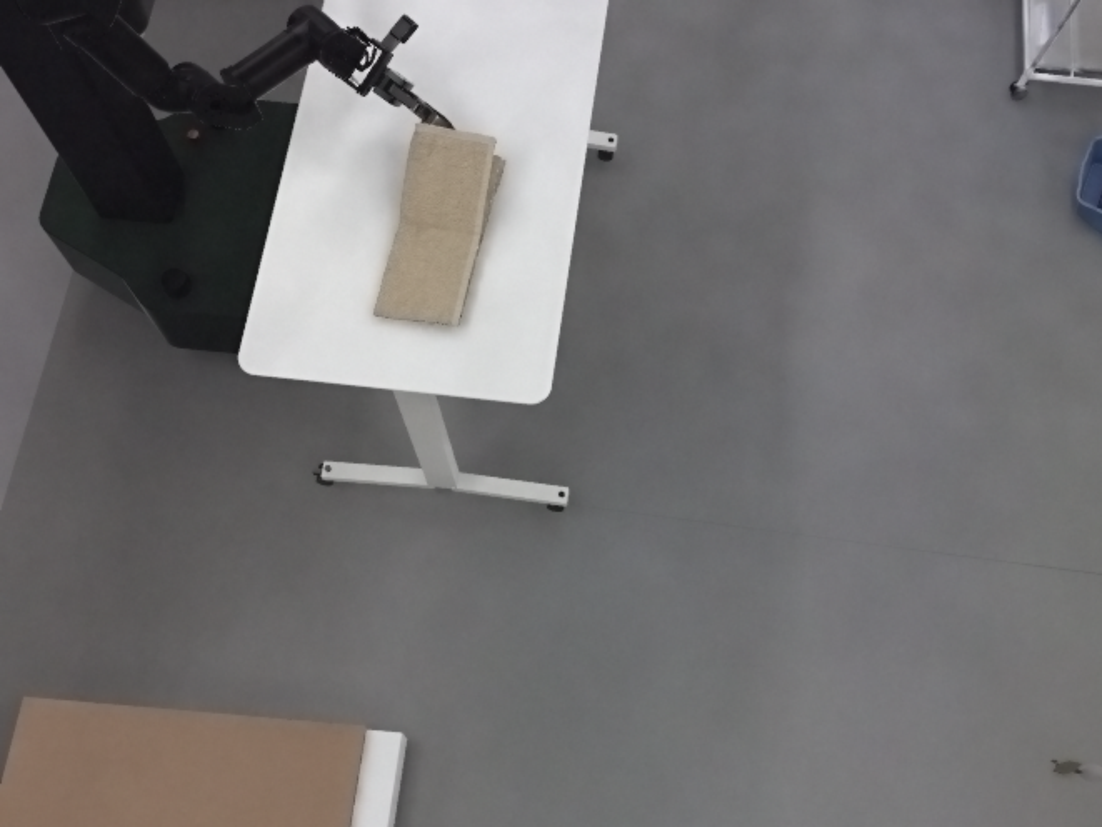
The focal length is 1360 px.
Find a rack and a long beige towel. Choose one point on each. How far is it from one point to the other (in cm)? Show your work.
Rack: pixel (1067, 39), depth ≈ 376.4 cm
Long beige towel: pixel (425, 269), depth ≈ 262.4 cm
Difference across the image ≈ 179.7 cm
Depth difference = 376.4 − 262.4 = 114.0 cm
Straight-line distance = √(difference across the image² + depth difference²) = √(179.7² + 114.0²) = 212.8 cm
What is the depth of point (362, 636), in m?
3.190
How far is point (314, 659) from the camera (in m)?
3.167
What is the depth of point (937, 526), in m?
3.323
